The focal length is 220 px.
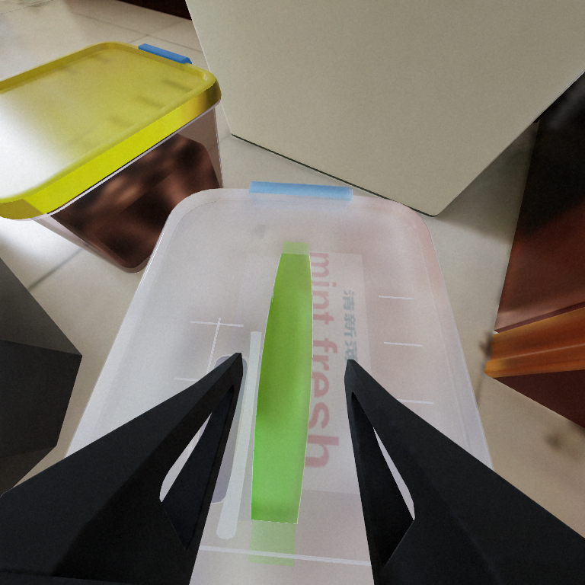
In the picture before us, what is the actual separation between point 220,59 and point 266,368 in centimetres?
51.1

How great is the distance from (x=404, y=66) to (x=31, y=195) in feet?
1.299

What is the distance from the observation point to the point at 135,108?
237mm

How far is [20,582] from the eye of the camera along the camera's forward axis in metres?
0.028

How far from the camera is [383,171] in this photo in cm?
36.8

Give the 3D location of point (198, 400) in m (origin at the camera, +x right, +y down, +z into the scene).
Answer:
(-0.028, 0.033, 0.065)

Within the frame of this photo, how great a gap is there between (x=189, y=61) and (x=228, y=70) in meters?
0.126

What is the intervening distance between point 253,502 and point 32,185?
277 mm

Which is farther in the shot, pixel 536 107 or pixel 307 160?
pixel 307 160

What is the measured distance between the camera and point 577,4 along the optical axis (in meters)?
0.172

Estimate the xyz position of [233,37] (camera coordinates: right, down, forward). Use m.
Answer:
(-0.089, -0.384, 0.325)

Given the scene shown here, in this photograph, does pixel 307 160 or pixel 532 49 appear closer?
pixel 532 49

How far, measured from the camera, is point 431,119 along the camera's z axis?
0.911ft

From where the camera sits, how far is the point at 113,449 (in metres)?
0.046

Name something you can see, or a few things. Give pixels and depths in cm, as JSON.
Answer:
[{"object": "yellow-lidded box", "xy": [142, 186], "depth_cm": 25.4}, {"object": "small clear box", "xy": [282, 188], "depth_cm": 17.1}]

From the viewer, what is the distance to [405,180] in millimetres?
360

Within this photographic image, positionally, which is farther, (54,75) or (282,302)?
(54,75)

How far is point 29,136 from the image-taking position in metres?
0.213
